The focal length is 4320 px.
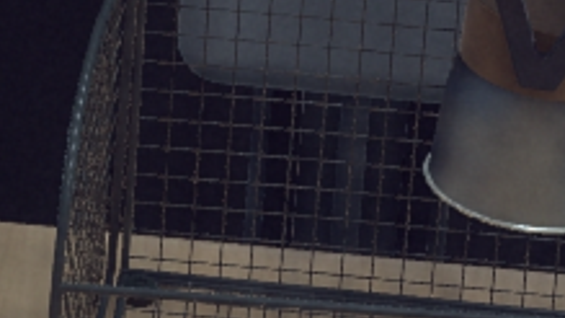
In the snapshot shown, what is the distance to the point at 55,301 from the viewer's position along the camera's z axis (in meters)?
1.601

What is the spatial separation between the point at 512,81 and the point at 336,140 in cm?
53.0

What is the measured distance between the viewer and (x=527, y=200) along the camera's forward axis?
5.407ft

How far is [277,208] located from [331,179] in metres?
0.032

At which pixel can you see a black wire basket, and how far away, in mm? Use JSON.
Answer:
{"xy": [65, 285], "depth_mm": 1597}

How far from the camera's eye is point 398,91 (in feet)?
6.587

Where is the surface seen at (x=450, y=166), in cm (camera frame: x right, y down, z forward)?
(6.5, 0.3, 166.1)

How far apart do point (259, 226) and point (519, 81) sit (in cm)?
56.9

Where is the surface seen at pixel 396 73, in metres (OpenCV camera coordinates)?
(0.053, -0.039, 2.001)

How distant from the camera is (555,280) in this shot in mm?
1808

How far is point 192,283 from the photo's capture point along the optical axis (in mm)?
1813

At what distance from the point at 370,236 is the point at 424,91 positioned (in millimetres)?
189

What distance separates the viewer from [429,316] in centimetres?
159.3

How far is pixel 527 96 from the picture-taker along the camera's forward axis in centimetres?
163.3

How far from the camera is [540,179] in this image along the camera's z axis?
5.394 feet
